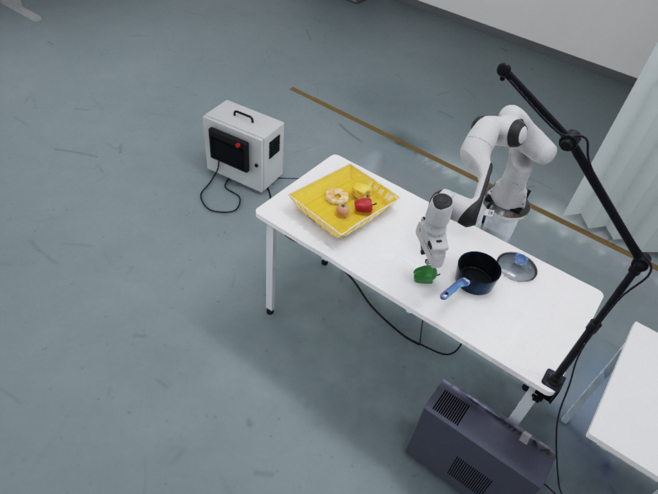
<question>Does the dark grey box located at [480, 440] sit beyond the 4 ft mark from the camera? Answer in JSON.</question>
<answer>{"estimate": true}</answer>
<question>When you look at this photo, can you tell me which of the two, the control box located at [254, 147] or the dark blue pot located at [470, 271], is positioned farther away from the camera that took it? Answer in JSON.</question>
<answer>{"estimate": "control box"}</answer>
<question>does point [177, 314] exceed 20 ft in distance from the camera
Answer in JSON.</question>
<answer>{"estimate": false}</answer>
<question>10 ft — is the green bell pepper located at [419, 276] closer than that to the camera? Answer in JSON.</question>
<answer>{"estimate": true}</answer>
